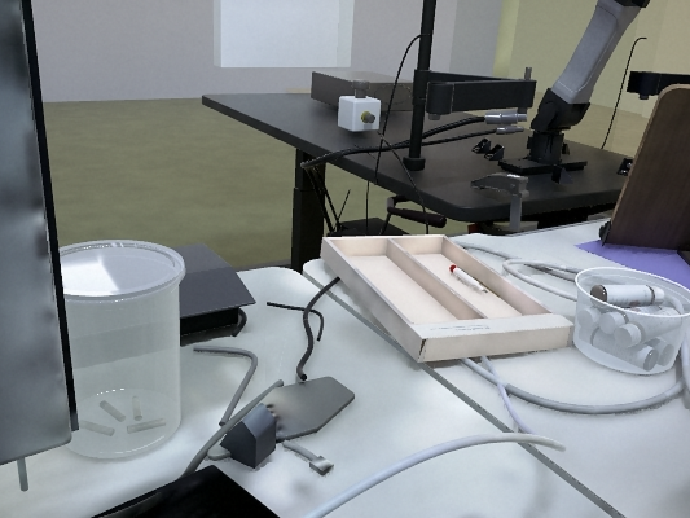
### From this vantage point, how far off is the small power adapter at pixel (241, 442)? (Unit: centimeters)
50

### How far do you reckon point (218, 325) is from the clear round container at pixel (629, 333)? (Unit: centimeters)
41

### What's the 3D distance the light wooden tray at pixel (414, 317) to the small power adapter at pixel (241, 442)? (Unit: centimeters)
29

